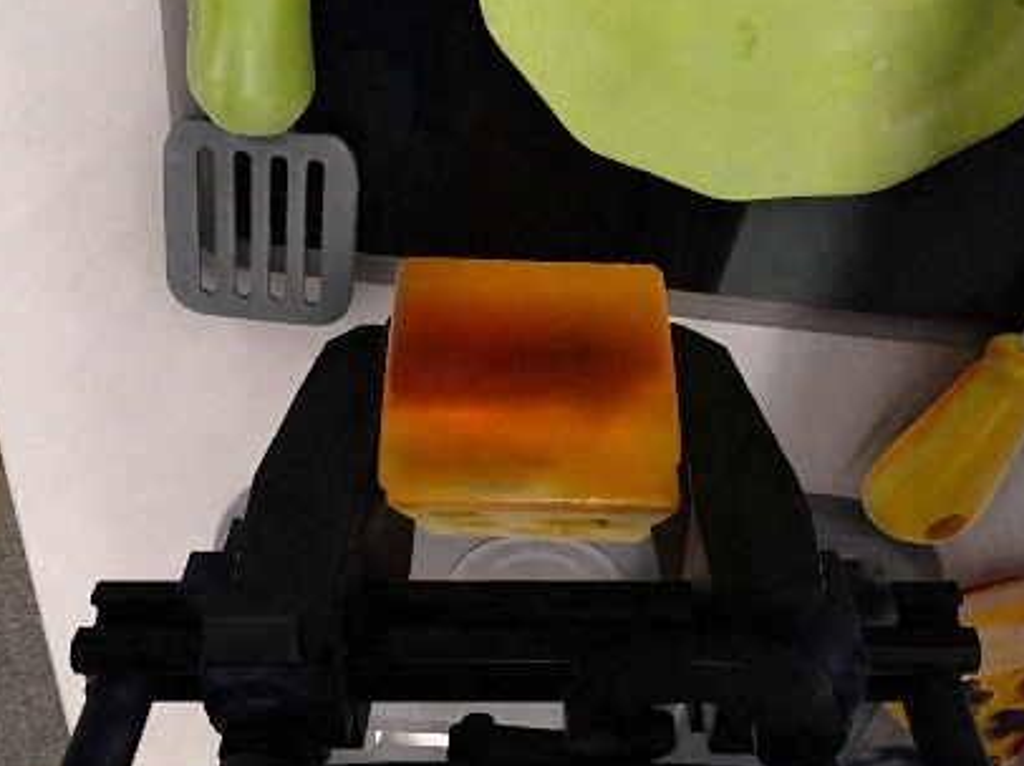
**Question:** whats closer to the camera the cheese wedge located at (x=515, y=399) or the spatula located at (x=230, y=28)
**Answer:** cheese wedge

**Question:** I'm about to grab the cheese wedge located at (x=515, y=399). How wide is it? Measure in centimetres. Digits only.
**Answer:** 3.6

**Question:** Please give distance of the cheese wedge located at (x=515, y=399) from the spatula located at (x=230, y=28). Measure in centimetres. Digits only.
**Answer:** 6.8

